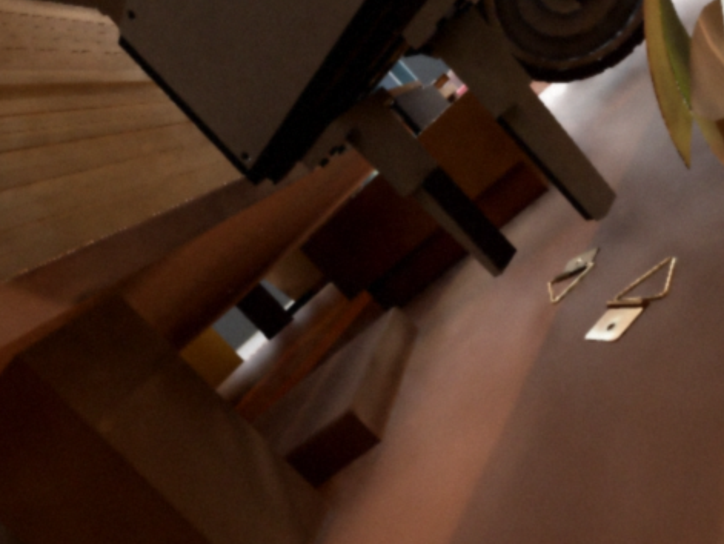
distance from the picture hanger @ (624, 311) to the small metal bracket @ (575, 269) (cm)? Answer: 4.8 cm
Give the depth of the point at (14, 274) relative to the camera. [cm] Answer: 24.6 cm
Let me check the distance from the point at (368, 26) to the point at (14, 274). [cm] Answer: 19.0 cm
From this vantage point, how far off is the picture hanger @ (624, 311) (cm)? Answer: 15.2 cm
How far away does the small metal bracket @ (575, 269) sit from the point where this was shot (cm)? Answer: 19.8 cm
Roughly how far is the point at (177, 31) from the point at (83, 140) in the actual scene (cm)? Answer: 16.3 cm
